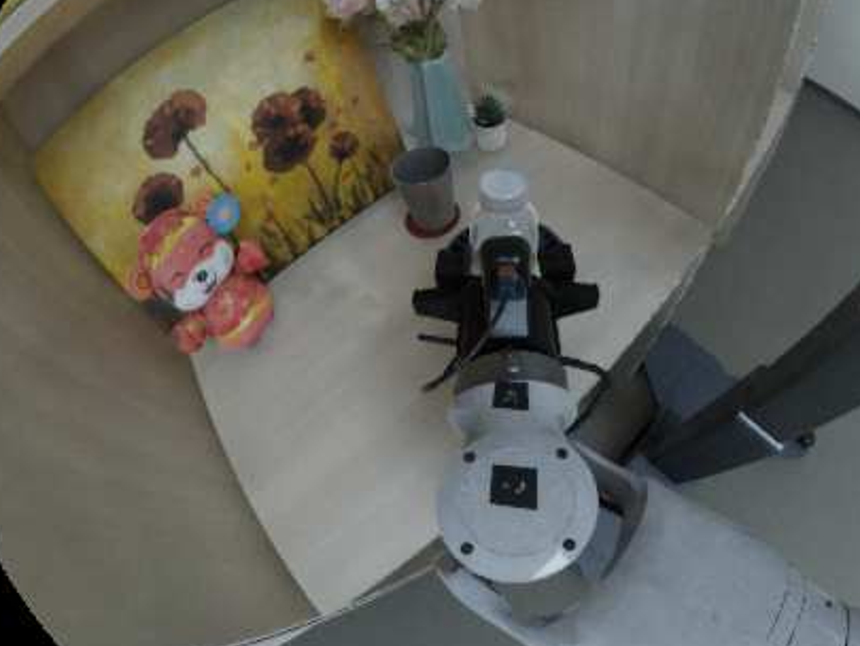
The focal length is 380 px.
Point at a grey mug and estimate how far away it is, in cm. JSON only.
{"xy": [425, 166], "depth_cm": 55.2}
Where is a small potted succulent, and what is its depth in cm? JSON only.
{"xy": [491, 113], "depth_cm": 60.5}
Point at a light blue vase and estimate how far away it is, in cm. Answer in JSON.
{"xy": [430, 109], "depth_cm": 55.4}
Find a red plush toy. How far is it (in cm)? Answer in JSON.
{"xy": [207, 287], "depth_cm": 39.2}
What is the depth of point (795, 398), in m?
0.360
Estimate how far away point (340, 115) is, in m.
0.512
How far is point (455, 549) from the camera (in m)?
0.138
